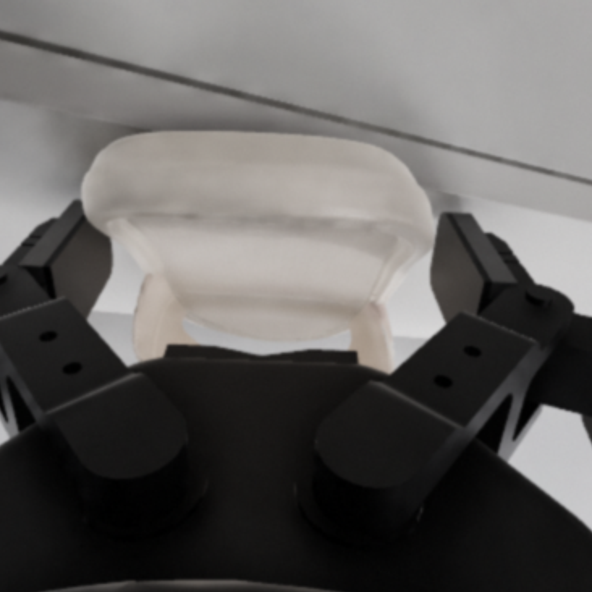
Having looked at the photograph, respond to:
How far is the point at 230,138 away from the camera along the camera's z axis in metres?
0.096

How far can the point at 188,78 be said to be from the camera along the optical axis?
11.2 centimetres

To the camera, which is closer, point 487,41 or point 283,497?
point 283,497

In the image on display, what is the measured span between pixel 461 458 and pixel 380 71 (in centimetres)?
9.3

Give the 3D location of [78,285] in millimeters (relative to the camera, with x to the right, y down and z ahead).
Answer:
(-49, -3, 128)

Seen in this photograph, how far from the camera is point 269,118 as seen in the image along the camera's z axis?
0.118m

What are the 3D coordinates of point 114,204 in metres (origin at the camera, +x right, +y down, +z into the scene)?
(-0.032, -0.016, 0.099)

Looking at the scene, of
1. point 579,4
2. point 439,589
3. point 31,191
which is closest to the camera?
point 439,589

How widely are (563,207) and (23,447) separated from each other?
0.458ft

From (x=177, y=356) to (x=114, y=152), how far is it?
39mm

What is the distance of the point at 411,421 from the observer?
6.9 cm

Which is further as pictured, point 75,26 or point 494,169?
point 494,169

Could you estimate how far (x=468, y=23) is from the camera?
148mm

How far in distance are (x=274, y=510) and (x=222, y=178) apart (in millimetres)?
50

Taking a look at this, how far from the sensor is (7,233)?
189mm

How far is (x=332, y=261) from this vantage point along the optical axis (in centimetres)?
16.6

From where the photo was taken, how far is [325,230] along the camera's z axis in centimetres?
12.9
